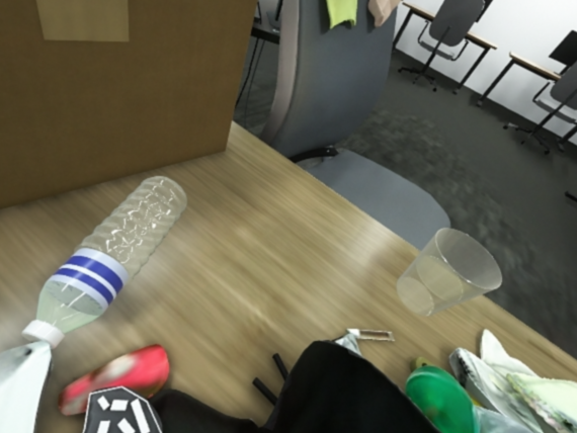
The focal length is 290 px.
[request] Which is further into the scene, the clear cup located at <456, 258> or the clear plastic bottle located at <116, 255>? Use a full sentence.
[reply] Of the clear cup located at <456, 258> and the clear plastic bottle located at <116, 255>, the more distant from the viewpoint is the clear cup.
[request] Determine whether the peach cloth located at <381, 1> is positioned at a distance of less than 100 centimetres from the camera. Reply YES or NO.
[reply] YES
[request] depth from camera for the red sachet located at <129, 368>
In centimeters, please. Use a full sentence.
[reply] Relative to the camera, the red sachet located at <129, 368> sits at a depth of 24.6 centimetres.
[request] How far from the camera would you say the surface at <363, 193> is in centimeters? Use a full sentence.
[reply] The picture puts the surface at <363, 193> at a depth of 86.9 centimetres.
[request] From the camera, how far is the surface at <371, 321> in centimeters? Use a full sentence.
[reply] Looking through the camera, the surface at <371, 321> is about 37.1 centimetres away.
